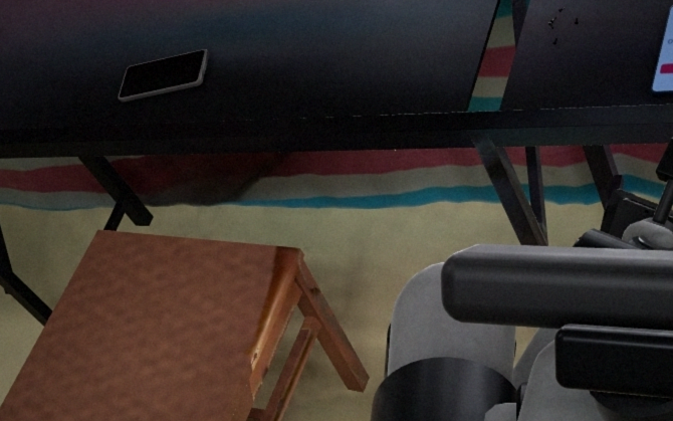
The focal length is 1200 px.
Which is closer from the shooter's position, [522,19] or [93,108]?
[522,19]

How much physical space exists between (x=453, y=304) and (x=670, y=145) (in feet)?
2.31

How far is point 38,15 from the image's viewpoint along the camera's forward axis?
2.31 m

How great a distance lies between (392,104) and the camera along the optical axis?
177.1cm

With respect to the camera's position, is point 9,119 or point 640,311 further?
point 9,119

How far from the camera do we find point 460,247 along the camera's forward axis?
2.50 metres

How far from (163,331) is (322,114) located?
1.691 feet

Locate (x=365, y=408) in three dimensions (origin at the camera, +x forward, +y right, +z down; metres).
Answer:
(2.350, 0.056, 0.389)

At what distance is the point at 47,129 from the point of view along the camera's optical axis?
2.07 metres

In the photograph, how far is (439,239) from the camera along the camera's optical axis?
253.8 cm

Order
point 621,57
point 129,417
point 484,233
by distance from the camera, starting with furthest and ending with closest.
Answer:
point 484,233
point 129,417
point 621,57

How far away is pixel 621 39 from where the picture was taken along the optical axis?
5.467 feet

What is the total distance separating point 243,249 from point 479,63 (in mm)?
590

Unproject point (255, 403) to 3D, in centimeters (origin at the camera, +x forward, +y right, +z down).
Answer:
(246.7, -16.6, 39.7)

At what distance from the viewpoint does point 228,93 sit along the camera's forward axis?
1.94 m

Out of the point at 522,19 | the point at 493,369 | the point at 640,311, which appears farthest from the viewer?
the point at 522,19

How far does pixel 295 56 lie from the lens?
6.325 ft

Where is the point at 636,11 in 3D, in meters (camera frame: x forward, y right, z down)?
(1.688, 0.422, -0.280)

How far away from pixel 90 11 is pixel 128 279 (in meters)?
0.50

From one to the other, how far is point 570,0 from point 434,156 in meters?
0.73

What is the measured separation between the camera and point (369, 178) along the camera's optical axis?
100.57 inches

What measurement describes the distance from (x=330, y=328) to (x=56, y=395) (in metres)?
0.50

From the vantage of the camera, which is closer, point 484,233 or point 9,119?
point 9,119
